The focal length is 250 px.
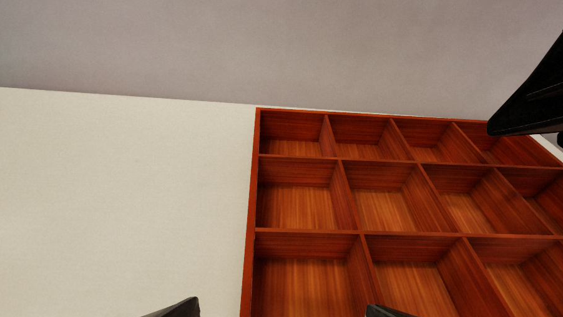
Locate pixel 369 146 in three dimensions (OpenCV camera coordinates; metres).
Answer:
(0.123, -0.017, 0.355)

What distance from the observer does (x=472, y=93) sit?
0.42 m

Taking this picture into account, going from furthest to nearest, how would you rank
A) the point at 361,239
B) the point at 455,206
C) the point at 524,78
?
the point at 524,78 → the point at 455,206 → the point at 361,239

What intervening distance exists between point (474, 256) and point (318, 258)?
0.12m

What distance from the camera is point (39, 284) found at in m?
0.19

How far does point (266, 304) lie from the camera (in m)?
0.19

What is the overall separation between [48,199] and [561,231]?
0.54m

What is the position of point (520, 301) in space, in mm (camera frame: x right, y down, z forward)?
(203, 122, 216)

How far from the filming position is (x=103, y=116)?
352mm

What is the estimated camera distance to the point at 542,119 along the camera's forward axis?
6.51 inches

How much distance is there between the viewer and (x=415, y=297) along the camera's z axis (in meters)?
0.21

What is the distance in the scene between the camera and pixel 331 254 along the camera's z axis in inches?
8.55

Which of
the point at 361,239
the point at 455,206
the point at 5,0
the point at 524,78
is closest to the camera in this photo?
the point at 361,239

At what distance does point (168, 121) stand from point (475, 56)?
1.521ft

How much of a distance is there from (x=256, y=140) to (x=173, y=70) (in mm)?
218

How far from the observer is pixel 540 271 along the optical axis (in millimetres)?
222

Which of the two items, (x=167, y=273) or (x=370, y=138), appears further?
(x=370, y=138)

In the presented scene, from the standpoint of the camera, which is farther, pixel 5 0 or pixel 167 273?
pixel 5 0

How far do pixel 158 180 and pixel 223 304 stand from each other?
6.03 inches

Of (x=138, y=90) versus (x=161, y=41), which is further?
(x=138, y=90)

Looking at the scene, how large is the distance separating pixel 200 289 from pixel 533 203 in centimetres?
38.3

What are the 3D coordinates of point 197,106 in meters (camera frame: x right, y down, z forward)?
(-0.134, -0.082, 0.393)

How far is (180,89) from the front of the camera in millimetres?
407
